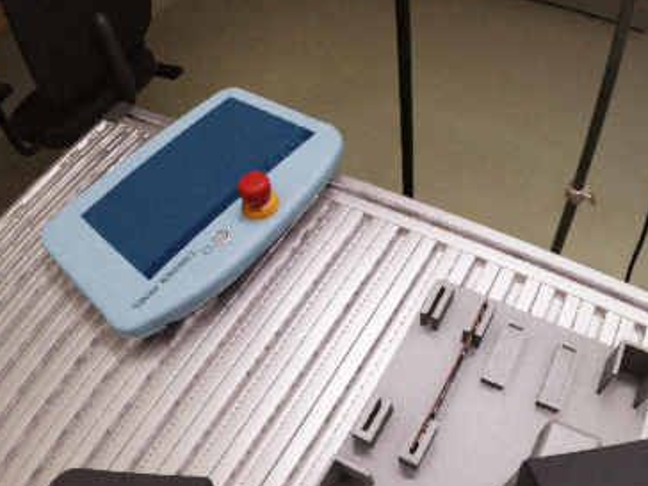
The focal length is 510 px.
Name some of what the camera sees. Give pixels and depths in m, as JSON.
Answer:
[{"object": "teach pendant", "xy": [132, 244], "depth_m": 0.459}]

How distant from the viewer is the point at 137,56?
5.066 feet

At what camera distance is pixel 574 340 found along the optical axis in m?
0.37

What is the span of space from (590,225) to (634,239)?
156 millimetres

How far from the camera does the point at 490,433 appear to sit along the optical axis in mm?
339

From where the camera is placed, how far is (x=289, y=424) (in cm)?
37.6

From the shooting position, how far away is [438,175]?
1.66m

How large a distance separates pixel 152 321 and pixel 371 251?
0.680ft

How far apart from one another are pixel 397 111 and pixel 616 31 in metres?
1.49

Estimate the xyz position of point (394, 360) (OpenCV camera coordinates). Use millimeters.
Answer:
(55, 93, 389)

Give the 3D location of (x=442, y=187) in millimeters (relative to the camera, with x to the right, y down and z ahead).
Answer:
(387, -184, 1621)

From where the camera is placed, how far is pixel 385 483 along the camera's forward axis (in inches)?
12.97

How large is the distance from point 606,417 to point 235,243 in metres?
0.34

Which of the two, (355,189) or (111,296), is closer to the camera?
(111,296)

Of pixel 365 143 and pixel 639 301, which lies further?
pixel 365 143

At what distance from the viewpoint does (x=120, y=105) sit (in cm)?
70.7

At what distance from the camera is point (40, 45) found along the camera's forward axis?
1083mm

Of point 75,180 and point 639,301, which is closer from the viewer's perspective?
point 639,301
